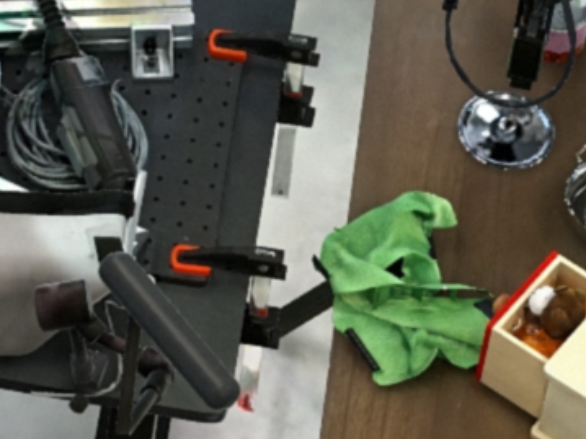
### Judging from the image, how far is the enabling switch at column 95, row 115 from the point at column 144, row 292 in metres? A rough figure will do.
Approx. 0.5 metres

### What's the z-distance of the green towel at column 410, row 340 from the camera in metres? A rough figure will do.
Approx. 4.6 metres

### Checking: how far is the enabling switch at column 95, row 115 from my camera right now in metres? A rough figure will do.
Approx. 4.6 metres

